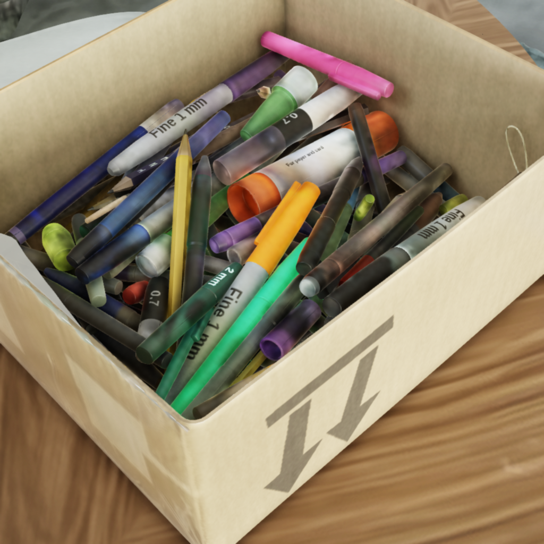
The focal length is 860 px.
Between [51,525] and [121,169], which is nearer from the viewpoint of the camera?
[51,525]

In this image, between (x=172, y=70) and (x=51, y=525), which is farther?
(x=172, y=70)

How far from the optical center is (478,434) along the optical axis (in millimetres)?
382

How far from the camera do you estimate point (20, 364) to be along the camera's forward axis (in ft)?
1.372

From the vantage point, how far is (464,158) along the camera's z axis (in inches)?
17.54

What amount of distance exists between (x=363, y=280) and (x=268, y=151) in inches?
4.14

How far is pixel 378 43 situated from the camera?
44.6cm

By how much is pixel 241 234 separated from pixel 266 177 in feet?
0.122

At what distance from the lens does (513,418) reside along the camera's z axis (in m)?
0.387

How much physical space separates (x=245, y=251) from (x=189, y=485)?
0.408 feet

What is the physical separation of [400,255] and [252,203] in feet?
0.300

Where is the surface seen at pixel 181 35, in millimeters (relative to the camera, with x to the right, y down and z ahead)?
(-47, -122, 442)

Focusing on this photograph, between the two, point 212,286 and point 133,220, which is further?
point 133,220

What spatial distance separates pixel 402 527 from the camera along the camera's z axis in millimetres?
356

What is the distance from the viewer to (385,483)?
1.211ft

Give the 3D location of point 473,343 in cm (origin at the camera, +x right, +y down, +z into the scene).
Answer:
(9.7, 3.5, 41.4)

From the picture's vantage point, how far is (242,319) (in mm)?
366
